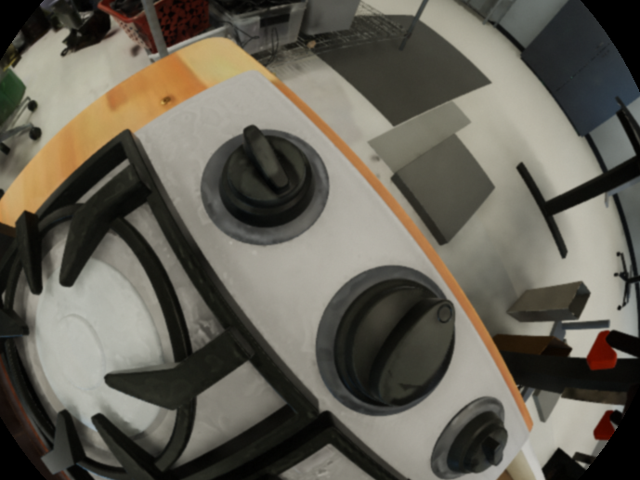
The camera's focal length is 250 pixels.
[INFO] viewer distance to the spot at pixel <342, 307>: 8 centimeters.
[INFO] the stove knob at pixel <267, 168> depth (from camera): 7 centimeters.
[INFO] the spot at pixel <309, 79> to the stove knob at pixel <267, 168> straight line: 102 centimeters.
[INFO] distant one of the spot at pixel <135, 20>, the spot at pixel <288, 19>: The spot at pixel <288, 19>.
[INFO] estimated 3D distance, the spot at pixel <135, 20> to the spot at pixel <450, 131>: 123 centimeters.
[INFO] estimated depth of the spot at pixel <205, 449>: 6 centimeters.
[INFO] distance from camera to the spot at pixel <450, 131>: 94 centimeters.
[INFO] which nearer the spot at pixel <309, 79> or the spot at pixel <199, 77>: The spot at pixel <199, 77>.
